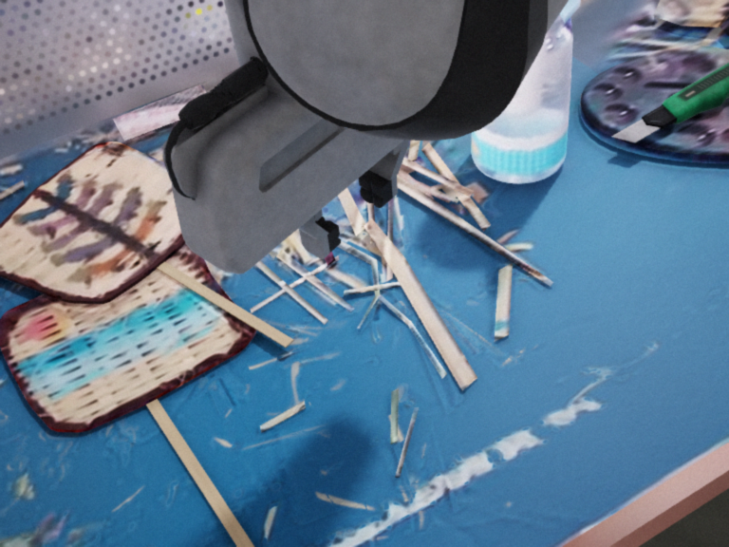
**how far away is the green utility knife near (x=677, y=108) from the camera in this shot**
726 millimetres

**Which one's further back, the long wooden strip near (x=455, y=359) or the leaf pattern woven panel near (x=83, y=248)?**
the leaf pattern woven panel

**ok so the blue striped woven panel near (x=102, y=372) and pixel (x=693, y=159), which one is further away from the camera in this shot**
pixel (x=693, y=159)

**Estimate the camera's range to pixel (x=225, y=186).**
379 millimetres

**Which one's nearer, pixel (x=319, y=224) or pixel (x=665, y=3)?**
pixel (x=319, y=224)

**How much distance lies between pixel (x=693, y=159) and the blue striped woven panel near (x=102, y=372), point to point?**
500 millimetres

